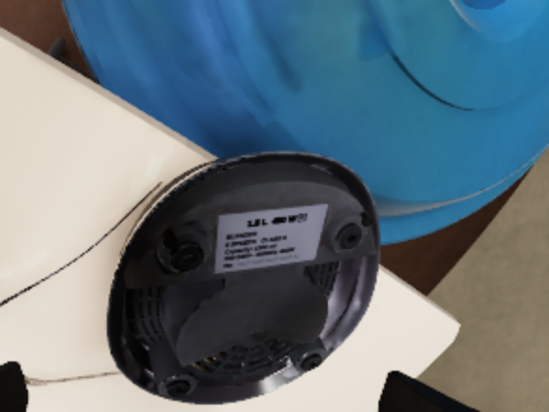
Distance from camera: which is greater, pixel [400, 218] or pixel [518, 23]? -> pixel [400, 218]
What depth does the camera see pixel [244, 205] at (cm)? -> 19.3
Estimate depth: pixel [362, 246]. Use cm. -> 23.8
I need the depth offset of pixel [137, 98] relative to pixel [237, 191], please. Use cm. -> 6.1
how far away is pixel [377, 160] from the camera in this shot
Use cm. -> 28.4
I need the actual distance from pixel [400, 218] to pixel [518, 23], not the on-screen one. Use cm. -> 21.2
